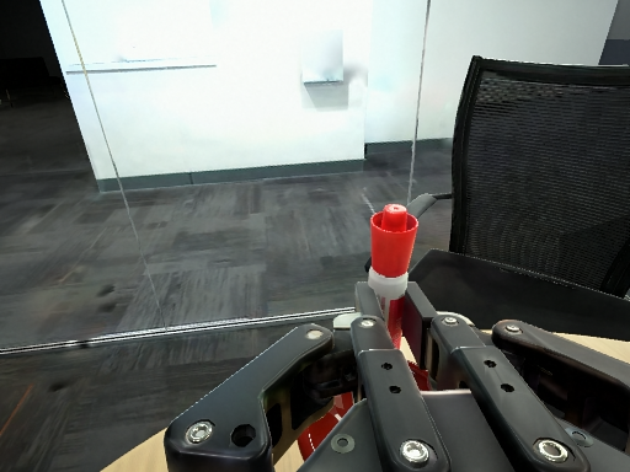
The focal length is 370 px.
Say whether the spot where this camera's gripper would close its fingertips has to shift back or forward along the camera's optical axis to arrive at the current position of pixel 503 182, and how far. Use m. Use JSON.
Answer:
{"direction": "forward", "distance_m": 0.709}

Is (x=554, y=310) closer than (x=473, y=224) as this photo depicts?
Yes

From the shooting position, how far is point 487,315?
2.452ft

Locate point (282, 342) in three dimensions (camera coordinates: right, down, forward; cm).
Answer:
(-1.0, 3.3, 11.4)

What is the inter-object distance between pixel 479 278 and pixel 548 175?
28.0 centimetres

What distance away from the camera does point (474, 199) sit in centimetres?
92.2

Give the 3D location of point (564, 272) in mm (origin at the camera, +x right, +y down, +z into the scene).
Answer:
(618, 90, 906)

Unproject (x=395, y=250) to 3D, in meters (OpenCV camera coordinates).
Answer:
(0.032, 0.006, 0.143)

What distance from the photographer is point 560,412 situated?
0.11m

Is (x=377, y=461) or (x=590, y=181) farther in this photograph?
(x=590, y=181)

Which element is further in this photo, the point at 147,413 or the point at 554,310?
the point at 147,413

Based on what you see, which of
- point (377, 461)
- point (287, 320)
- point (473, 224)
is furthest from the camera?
point (287, 320)

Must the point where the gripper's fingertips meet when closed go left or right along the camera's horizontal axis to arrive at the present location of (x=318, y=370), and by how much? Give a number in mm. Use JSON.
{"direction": "left", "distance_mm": 31}

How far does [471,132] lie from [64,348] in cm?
156.6

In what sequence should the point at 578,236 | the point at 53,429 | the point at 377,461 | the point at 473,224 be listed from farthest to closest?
the point at 53,429, the point at 473,224, the point at 578,236, the point at 377,461

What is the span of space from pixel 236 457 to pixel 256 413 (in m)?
0.01

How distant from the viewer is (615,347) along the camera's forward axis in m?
0.35

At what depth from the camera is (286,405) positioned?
103 mm

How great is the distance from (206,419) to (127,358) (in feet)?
4.88

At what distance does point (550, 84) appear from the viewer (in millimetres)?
801

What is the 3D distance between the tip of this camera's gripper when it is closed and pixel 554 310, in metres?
0.76

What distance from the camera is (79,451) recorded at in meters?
1.05

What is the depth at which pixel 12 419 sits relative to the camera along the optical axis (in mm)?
1142

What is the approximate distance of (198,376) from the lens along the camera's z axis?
4.147 feet

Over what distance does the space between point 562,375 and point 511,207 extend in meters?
0.89

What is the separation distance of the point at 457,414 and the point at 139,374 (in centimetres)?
143.0

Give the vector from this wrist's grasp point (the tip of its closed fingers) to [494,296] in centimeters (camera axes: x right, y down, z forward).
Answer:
(36.1, 10.4, 63.2)
